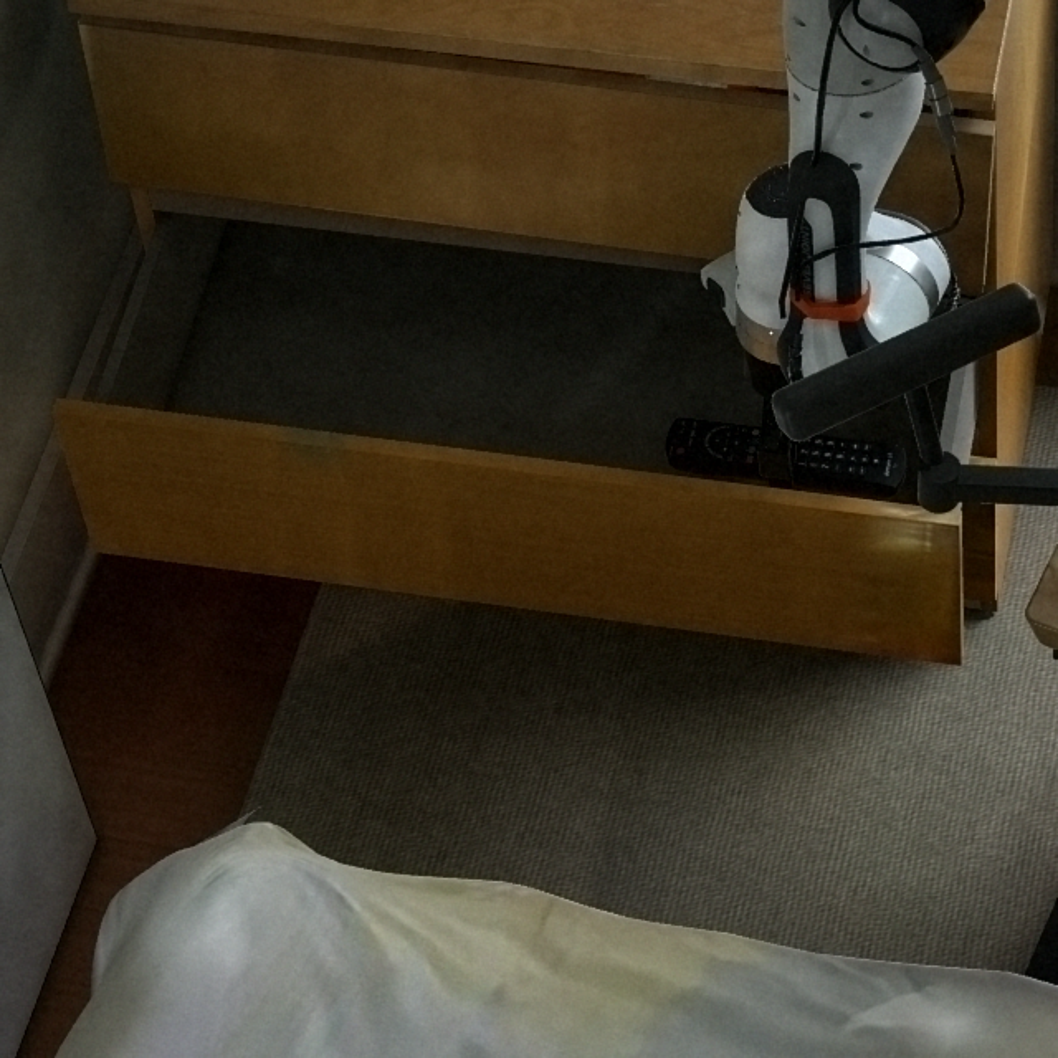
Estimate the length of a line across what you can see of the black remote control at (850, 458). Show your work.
Physical span ≈ 5.1 cm
Edges: (846, 494), (853, 439)
Apparent span = √((853 - 846)² + (494 - 439)²) = 55 px
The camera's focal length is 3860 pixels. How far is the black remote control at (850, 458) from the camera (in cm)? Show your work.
Distance = focal length · physical span / apparent span = 3860 · 5.1 / 55 = 357.9 cm
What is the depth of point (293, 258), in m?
3.732
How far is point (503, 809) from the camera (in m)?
3.682
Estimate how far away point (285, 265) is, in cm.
372.8
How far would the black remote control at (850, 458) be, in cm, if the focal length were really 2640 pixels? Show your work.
Distance = focal length · physical span / apparent span = 2640 · 5.1 / 55 = 244.8 cm
